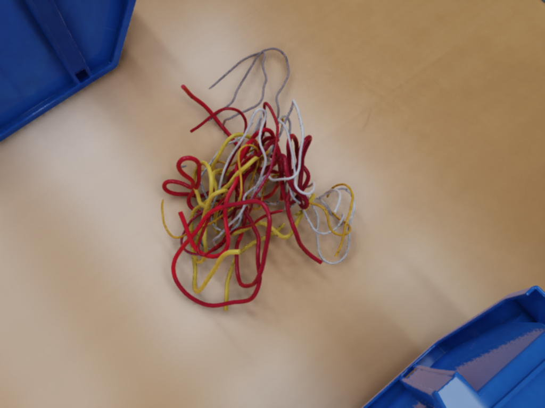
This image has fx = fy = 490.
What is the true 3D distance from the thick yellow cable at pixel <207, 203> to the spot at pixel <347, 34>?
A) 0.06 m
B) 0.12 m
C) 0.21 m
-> C)
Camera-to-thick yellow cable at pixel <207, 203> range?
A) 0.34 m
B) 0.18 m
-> A)
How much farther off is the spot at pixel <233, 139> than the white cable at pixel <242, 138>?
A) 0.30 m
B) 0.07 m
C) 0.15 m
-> B)
